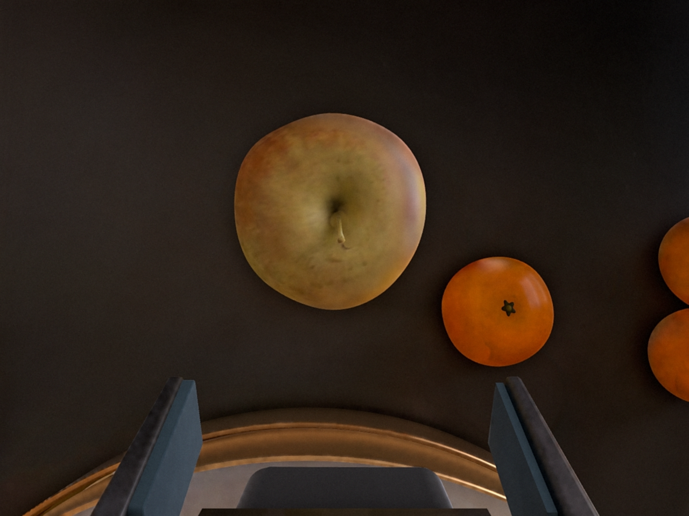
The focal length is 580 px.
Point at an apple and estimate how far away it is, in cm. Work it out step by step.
Location: (323, 184)
Edge pixels: (329, 113), (329, 309)
Size in pixels = 309 − 113 = 196 px
Actual size ≈ 7.3 cm
Distance from the camera = focal length × actual size / size in pixels = 580 × 7.3 / 196 = 21.6 cm
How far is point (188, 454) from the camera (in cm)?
14.5
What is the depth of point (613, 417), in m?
0.266
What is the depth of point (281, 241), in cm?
20.5
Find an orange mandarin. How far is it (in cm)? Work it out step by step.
Location: (477, 309)
Edge pixels: (445, 329), (550, 294)
Size in pixels = √((550 − 445)² + (329 − 294)²) = 111 px
Actual size ≈ 4.5 cm
Distance from the camera = focal length × actual size / size in pixels = 580 × 4.5 / 111 = 23.5 cm
